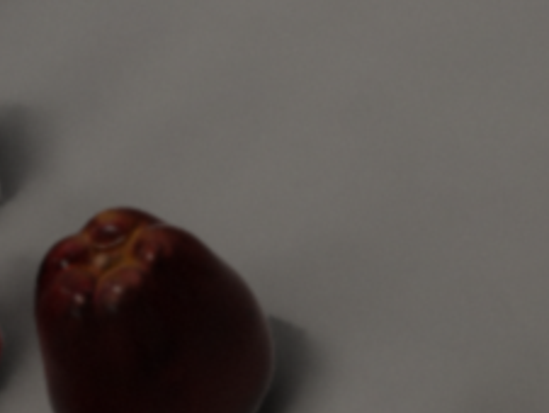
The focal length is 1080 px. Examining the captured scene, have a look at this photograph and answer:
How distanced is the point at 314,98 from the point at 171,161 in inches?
2.71

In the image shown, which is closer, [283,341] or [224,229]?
[283,341]

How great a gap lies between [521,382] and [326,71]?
20.0cm

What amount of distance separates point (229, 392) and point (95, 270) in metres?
0.055

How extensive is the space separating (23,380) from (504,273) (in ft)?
0.596

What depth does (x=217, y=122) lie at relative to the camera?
48.5cm

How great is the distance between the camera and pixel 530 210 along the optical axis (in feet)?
1.260

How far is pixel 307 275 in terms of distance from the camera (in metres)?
0.396

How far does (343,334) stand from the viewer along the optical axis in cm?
37.0

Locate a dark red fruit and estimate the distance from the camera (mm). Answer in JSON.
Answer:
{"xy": [120, 290], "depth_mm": 302}

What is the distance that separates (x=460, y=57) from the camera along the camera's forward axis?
18.22 inches

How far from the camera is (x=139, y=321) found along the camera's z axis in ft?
0.992

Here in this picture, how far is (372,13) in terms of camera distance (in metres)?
0.509

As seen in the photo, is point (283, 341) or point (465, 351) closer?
point (465, 351)

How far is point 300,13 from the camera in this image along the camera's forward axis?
0.530 m

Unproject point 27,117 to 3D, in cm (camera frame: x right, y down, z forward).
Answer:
(-12.3, -4.4, 53.9)

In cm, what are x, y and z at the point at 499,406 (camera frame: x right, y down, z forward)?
(6.9, 6.2, 32.8)
